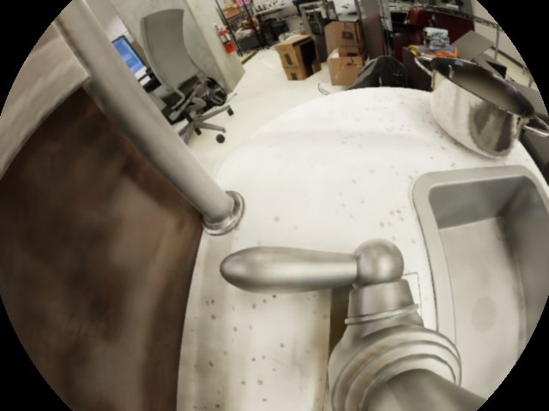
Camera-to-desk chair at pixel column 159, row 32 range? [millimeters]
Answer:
718 mm.
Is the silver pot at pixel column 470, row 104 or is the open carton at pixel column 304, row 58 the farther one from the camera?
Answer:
The open carton.
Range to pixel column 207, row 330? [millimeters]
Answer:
119 mm.
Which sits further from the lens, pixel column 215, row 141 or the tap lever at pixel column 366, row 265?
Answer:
Pixel column 215, row 141.
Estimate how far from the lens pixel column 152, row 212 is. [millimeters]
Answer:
119 mm.
